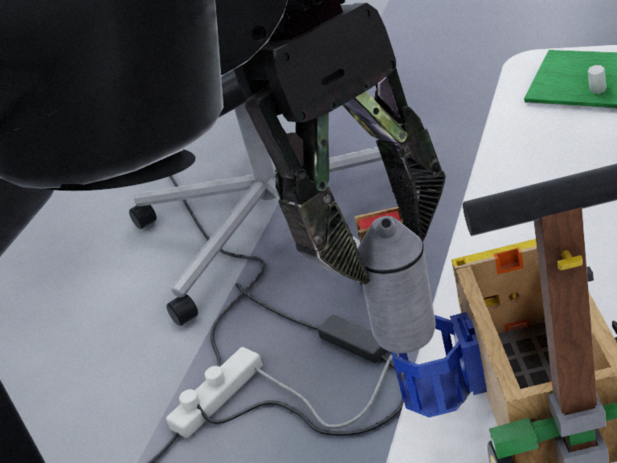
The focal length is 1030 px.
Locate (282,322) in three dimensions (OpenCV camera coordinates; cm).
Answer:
(-5.4, 18.9, 214.4)

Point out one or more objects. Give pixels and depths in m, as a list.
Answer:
- handle (562,228): 0.546 m
- power strip (189,422): 1.922 m
- green toy component (518,432): 0.642 m
- lid (565,73): 1.143 m
- bee smoker (400,256): 0.657 m
- blue cage (451,372): 0.768 m

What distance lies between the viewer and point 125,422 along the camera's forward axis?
2.00m

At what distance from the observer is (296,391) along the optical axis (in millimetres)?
1951

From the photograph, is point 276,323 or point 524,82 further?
point 276,323

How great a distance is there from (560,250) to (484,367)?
18.7cm

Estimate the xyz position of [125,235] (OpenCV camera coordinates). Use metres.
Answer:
(-0.447, 0.011, 2.525)

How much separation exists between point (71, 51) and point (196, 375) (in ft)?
5.99

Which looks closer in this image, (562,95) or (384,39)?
(384,39)

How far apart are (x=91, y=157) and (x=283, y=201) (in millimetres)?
353

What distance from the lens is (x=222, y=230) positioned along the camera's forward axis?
2.25 metres

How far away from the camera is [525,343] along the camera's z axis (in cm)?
78.0

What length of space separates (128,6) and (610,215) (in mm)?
746

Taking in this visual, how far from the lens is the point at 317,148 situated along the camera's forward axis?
24.53 inches

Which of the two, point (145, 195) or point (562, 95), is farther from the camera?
point (145, 195)

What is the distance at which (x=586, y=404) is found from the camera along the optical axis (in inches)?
24.61

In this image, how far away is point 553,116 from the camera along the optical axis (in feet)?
3.62

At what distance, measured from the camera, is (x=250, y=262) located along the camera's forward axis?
2333 millimetres
